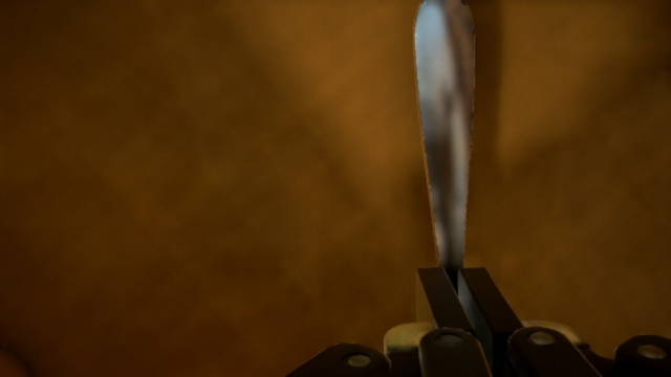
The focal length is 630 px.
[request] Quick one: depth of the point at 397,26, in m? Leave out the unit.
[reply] 0.201
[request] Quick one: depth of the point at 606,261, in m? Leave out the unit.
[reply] 0.230
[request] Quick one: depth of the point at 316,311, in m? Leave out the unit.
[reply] 0.200
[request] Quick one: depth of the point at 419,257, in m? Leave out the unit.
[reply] 0.209
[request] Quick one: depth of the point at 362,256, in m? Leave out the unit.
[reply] 0.203
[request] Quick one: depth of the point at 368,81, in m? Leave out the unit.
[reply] 0.199
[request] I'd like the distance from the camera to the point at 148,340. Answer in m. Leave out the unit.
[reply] 0.186
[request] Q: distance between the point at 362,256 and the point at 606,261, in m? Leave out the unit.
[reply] 0.094
